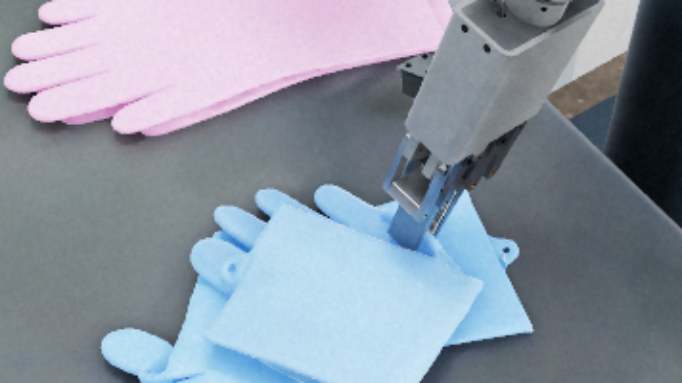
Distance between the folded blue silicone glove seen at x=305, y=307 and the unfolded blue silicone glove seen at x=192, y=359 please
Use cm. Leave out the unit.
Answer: 7.7
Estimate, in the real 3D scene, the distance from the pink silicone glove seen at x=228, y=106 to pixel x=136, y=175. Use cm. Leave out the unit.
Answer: 8.8
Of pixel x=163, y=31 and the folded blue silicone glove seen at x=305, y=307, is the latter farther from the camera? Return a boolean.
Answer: false
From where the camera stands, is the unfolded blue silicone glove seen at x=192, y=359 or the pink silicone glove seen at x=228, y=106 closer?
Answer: unfolded blue silicone glove
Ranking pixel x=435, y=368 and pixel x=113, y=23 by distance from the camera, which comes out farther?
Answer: pixel x=113, y=23
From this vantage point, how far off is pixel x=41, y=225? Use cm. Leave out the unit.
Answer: 91.1
